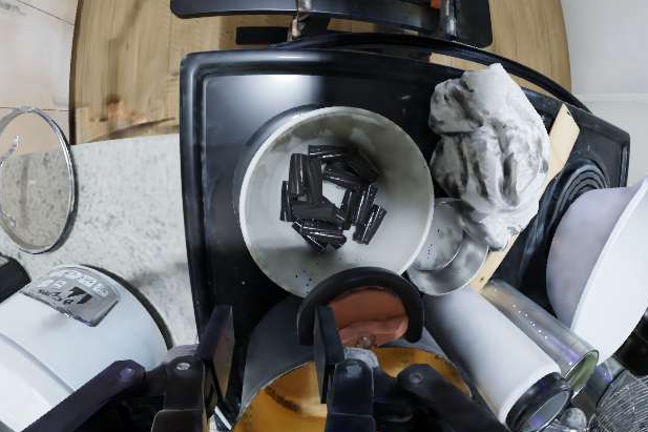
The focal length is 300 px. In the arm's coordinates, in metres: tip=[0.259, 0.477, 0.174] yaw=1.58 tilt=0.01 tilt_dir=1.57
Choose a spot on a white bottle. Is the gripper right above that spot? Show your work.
White bottle: pixel (517, 374)
Going straight down, the gripper lands at: (277, 222)
Offset right in the picture: about 0.193 m
Offset up in the picture: about -0.086 m
Picture right, in the arm's axes = (cos(yaw), sin(yaw)) = (cos(1.58), sin(1.58)) = (-0.009, 1.000)
Picture up, in the arm's axes = (-sin(yaw), cos(yaw)) = (-1.000, -0.009)
Move = offset right * picture right + offset up * picture up = 0.193 * (-0.009, 1.000) + (-0.086) * (-1.000, -0.009) = (0.084, 0.194) m
Goal = tip + move = (0.259, 0.477) + (0.084, 0.194) = (0.343, 0.671) m
Distance to move = sqrt(0.084^2 + 0.194^2) = 0.211 m
Lined up (within 0.02 m)? 0.211 >= 0.02, so no
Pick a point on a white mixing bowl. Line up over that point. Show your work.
White mixing bowl: pixel (610, 235)
Going straight down, the gripper lands at: (277, 222)
Offset right in the picture: about 0.353 m
Offset up in the picture: about 0.016 m (as if seen from straight overhead; perspective puts the point's pixel below the landing spot)
Picture right, in the arm's axes = (cos(yaw), sin(yaw)) = (cos(1.58), sin(1.58)) = (-0.009, 1.000)
Picture up, in the arm's axes = (-sin(yaw), cos(yaw)) = (-1.000, -0.009)
Move = offset right * picture right + offset up * picture up = 0.353 * (-0.009, 1.000) + 0.016 * (-1.000, -0.009) = (-0.019, 0.353) m
Goal = tip + move = (0.259, 0.477) + (-0.019, 0.353) = (0.240, 0.830) m
Distance to move = sqrt((-0.019)^2 + 0.353^2) = 0.354 m
Lined up before moving (within 0.02 m)? 0.354 >= 0.02, so no
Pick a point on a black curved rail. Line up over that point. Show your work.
Black curved rail: pixel (410, 41)
Going straight down, the gripper lands at: (277, 222)
Offset right in the picture: about 0.167 m
Offset up in the picture: about 0.215 m
Picture right, in the arm's axes = (cos(yaw), sin(yaw)) = (cos(1.58), sin(1.58)) = (-0.009, 1.000)
Picture up, in the arm's axes = (-sin(yaw), cos(yaw)) = (-1.000, -0.009)
Move = offset right * picture right + offset up * picture up = 0.167 * (-0.009, 1.000) + 0.215 * (-1.000, -0.009) = (-0.217, 0.165) m
Goal = tip + move = (0.259, 0.477) + (-0.217, 0.165) = (0.042, 0.642) m
Distance to move = sqrt((-0.217)^2 + 0.165^2) = 0.273 m
Lined up before moving (within 0.02 m)? 0.273 >= 0.02, so no
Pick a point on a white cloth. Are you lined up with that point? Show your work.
White cloth: pixel (495, 132)
Going straight down, the gripper lands at: (277, 222)
Offset right in the picture: about 0.214 m
Offset up in the picture: about 0.099 m
Picture right, in the arm's axes = (cos(yaw), sin(yaw)) = (cos(1.58), sin(1.58)) = (-0.009, 1.000)
Picture up, in the arm's axes = (-sin(yaw), cos(yaw)) = (-1.000, -0.009)
Move = offset right * picture right + offset up * picture up = 0.214 * (-0.009, 1.000) + 0.099 * (-1.000, -0.009) = (-0.101, 0.213) m
Goal = tip + move = (0.259, 0.477) + (-0.101, 0.213) = (0.158, 0.690) m
Distance to move = sqrt((-0.101)^2 + 0.213^2) = 0.236 m
Lined up (within 0.02 m)? 0.236 >= 0.02, so no
